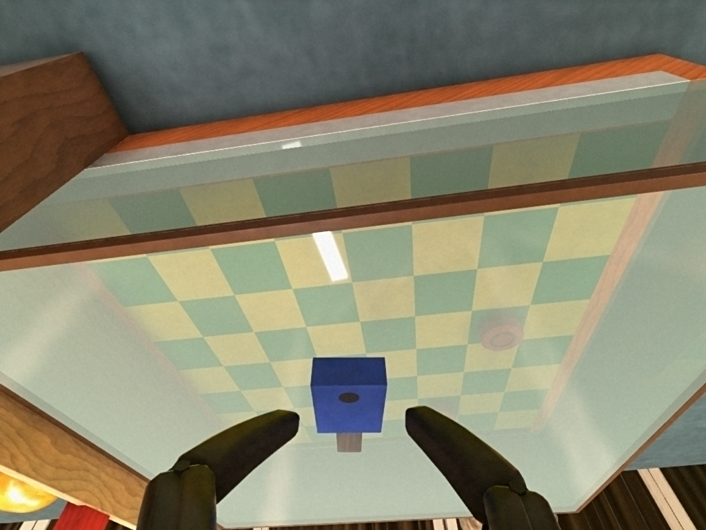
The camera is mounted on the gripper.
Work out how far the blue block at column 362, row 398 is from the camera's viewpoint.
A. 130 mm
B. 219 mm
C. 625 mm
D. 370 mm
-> A
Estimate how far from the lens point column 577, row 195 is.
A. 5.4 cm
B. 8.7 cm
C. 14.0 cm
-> B
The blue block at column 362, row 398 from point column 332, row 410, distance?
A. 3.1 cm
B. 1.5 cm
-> B
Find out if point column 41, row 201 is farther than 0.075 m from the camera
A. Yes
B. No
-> A
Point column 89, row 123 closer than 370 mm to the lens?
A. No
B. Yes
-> B
